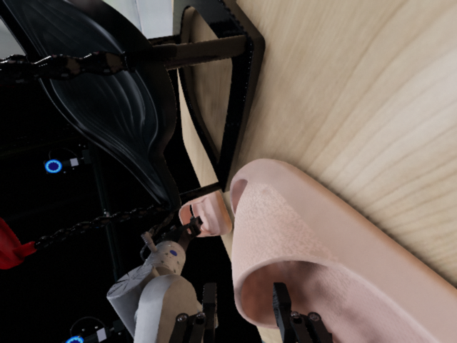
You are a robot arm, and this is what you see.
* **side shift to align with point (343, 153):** 5.8 centimetres to the right
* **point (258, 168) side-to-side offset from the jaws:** 1.6 centimetres to the right
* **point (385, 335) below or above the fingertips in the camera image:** below
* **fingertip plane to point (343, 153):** 1.0 centimetres
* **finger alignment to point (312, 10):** 3.6 centimetres to the right, 17.4 centimetres up
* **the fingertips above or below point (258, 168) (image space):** below
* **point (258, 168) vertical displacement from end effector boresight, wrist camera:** 6.9 centimetres up
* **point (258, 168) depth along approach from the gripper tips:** 7.0 centimetres
